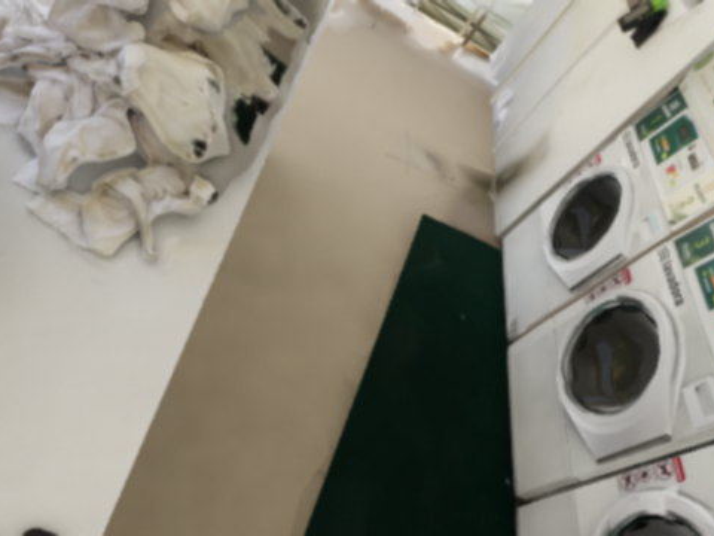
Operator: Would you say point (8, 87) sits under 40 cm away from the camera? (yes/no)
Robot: No
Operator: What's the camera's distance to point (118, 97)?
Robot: ~83.4 cm
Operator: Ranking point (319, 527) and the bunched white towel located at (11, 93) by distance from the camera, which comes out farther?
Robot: Point (319, 527)
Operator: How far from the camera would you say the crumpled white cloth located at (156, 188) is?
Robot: ~88.0 cm
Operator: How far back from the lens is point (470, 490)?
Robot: ~196.7 cm
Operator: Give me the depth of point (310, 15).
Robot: ~118.9 cm
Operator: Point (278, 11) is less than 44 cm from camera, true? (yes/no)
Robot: No
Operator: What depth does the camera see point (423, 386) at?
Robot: ~213.3 cm
